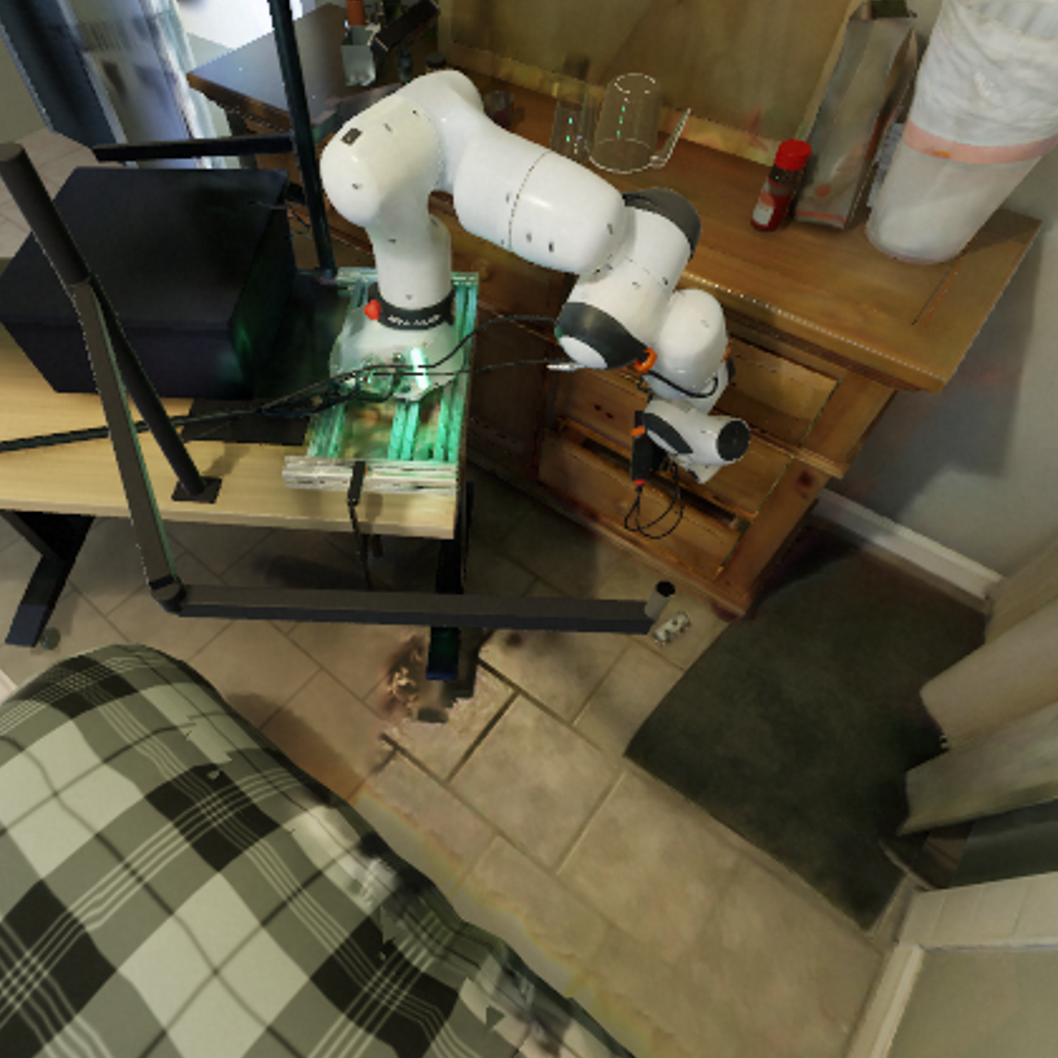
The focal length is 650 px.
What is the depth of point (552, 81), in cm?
141.0
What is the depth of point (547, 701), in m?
1.634
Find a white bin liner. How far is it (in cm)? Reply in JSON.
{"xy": [1018, 21], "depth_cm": 94.7}
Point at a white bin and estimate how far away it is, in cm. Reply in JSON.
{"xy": [908, 230], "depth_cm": 105.6}
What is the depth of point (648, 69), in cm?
128.1
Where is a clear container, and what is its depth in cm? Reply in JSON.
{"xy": [620, 149], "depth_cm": 123.4}
